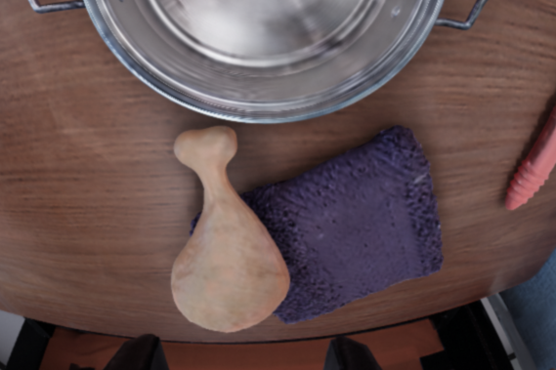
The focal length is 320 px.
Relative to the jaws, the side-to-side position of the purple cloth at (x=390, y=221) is 0.064 m to the right.
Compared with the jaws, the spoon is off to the right.
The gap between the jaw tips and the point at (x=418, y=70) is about 0.125 m.
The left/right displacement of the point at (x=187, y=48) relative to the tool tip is 0.020 m to the left.
